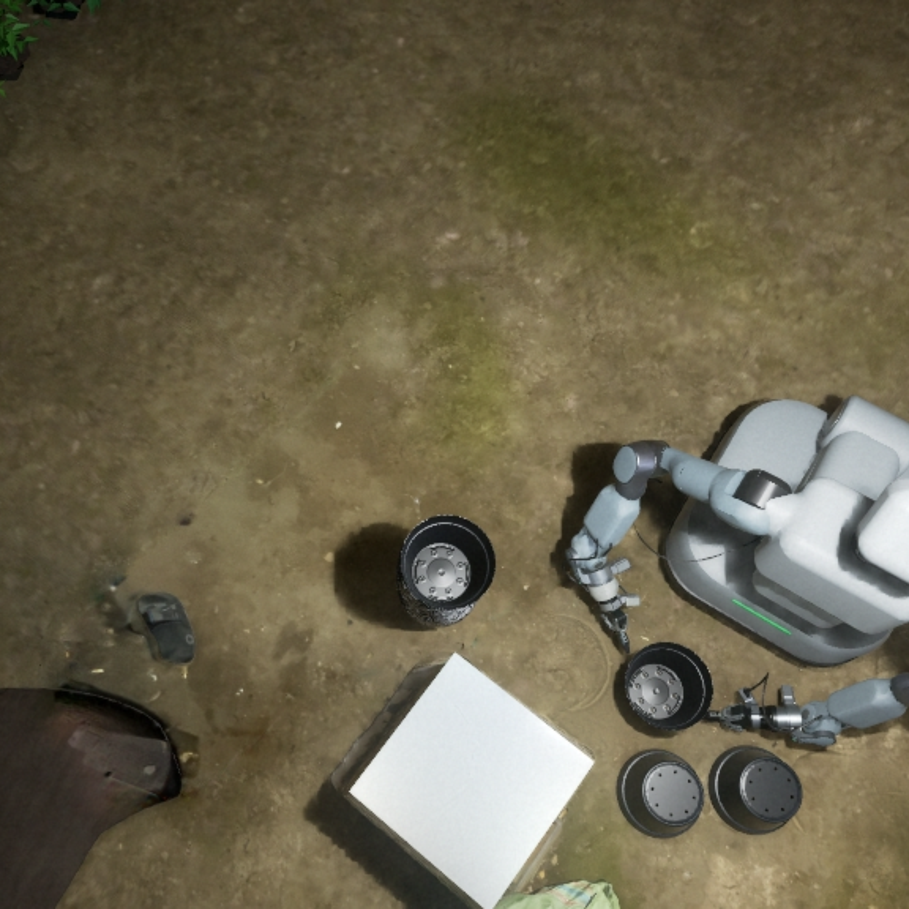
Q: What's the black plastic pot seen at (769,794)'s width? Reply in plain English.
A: About 23 centimetres across.
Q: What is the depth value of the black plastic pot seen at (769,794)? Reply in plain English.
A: The camera is 226 centimetres from the black plastic pot seen at (769,794).
